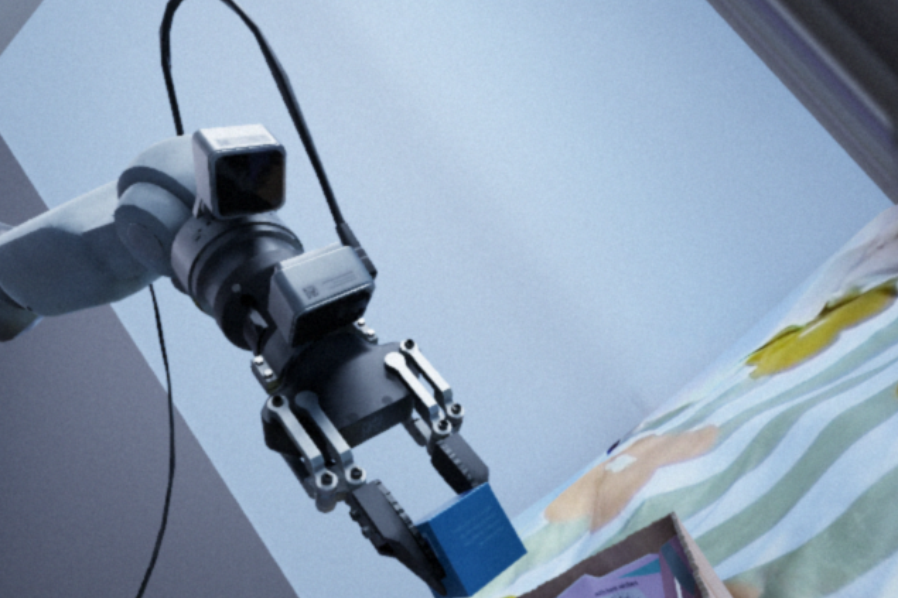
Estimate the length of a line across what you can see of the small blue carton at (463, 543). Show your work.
True size ~ 3.9 cm
Edges: (441, 505), (486, 584)
Size in the image = sqrt((486 - 441)**2 + (584 - 505)**2) = 91 px
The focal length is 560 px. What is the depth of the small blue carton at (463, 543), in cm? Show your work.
Depth = focal length * true size / size in the image = 560 * 3.9 / 91 = 24.0 cm
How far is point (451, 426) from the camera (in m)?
0.298
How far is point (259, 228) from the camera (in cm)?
33.2
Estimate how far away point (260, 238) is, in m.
0.333
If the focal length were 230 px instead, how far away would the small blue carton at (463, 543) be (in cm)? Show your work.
Depth = focal length * true size / size in the image = 230 * 3.9 / 91 = 9.9 cm
